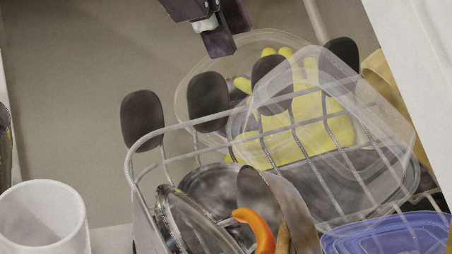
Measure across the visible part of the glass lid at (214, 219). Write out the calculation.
True size ~ 8.7 cm
Edges: (156, 219), (263, 219)
Apparent size = 263 - 156 = 107 px
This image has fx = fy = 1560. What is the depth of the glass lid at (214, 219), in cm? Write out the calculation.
Depth = focal length * true size / apparent size = 1560 * 8.7 / 107 = 126.8 cm
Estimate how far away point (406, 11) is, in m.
0.935
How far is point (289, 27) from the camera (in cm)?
193.0
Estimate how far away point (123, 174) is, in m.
1.754
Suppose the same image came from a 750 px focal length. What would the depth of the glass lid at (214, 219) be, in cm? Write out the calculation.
Depth = focal length * true size / apparent size = 750 * 8.7 / 107 = 61.0 cm
